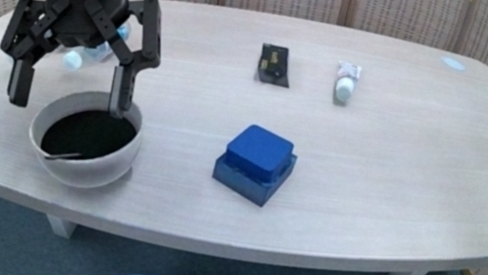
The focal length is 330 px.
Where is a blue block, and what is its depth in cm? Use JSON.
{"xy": [257, 153], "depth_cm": 32.1}
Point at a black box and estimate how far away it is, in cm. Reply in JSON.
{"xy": [279, 56], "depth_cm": 56.4}
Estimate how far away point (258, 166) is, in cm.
30.7
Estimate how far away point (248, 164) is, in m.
0.32
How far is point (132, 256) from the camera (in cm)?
95.5
